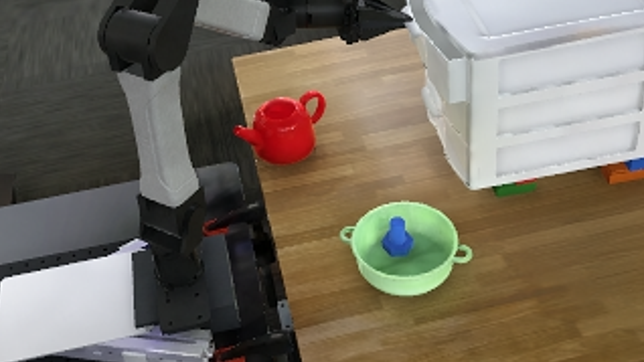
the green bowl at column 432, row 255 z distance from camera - 1.3 m
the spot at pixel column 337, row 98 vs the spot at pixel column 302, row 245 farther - the spot at pixel column 337, row 98
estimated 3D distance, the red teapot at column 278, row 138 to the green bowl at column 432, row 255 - 0.3 m
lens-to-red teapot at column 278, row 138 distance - 1.5 m
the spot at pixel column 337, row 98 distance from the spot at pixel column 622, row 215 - 0.6 m
